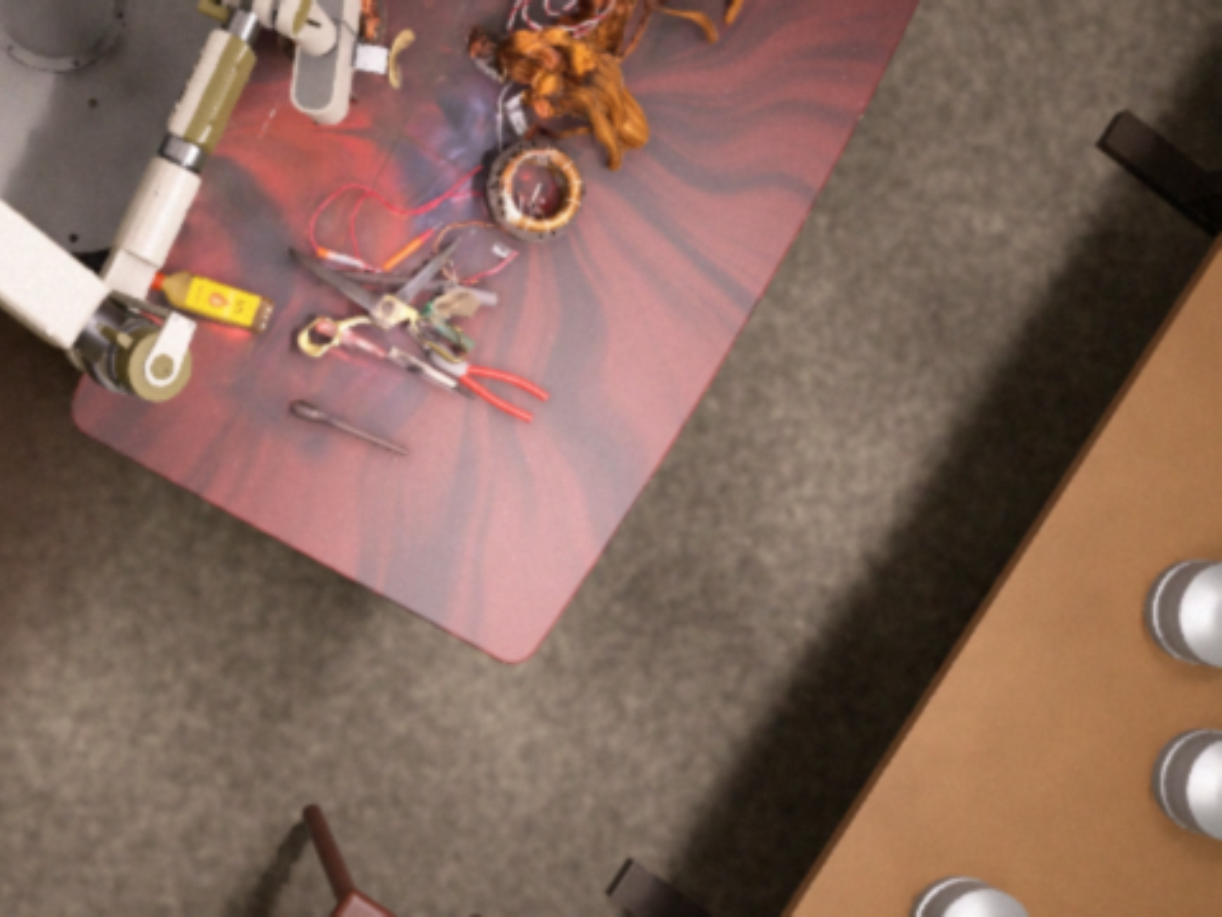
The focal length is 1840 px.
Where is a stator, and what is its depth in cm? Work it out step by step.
Position in the image: (553, 225)
Edge pixels: (483, 191), (584, 191)
Size in pixels = 584 - 483 = 101 px
Physical size ~ 11.9 cm
Depth = focal length * physical size / size in pixels = 1840 * 11.9 / 101 = 216.8 cm
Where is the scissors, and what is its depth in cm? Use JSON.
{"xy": [383, 309], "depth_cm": 216.4}
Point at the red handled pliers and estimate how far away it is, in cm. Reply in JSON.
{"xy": [464, 370], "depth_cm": 219.8}
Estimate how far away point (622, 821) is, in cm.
298.3
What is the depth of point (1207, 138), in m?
3.16
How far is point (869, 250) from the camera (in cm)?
305.6
